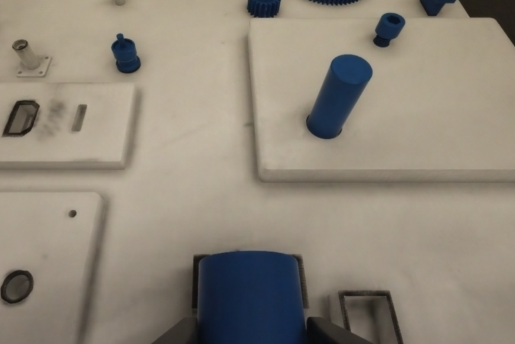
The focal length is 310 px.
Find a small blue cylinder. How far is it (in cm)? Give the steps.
Position in the image: (385, 25)
Endpoints: (377, 24), (398, 35)
Apparent size = sqrt((398 - 377)**2 + (35 - 24)**2) = 24 px
Actual size ~ 1.3 cm
Distance = focal length * actual size / apparent size = 310 * 1.3 / 24 = 16.8 cm
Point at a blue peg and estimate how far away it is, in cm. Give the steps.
Position in the image: (336, 93)
Endpoints: (313, 134), (358, 56)
Apparent size = sqrt((358 - 313)**2 + (134 - 56)**2) = 90 px
Actual size ~ 3.9 cm
Distance = focal length * actual size / apparent size = 310 * 3.9 / 90 = 13.4 cm
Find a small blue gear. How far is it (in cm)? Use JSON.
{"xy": [267, 7], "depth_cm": 20.8}
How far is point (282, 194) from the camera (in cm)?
14.8
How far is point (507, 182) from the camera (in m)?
0.151
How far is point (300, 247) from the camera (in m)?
0.135
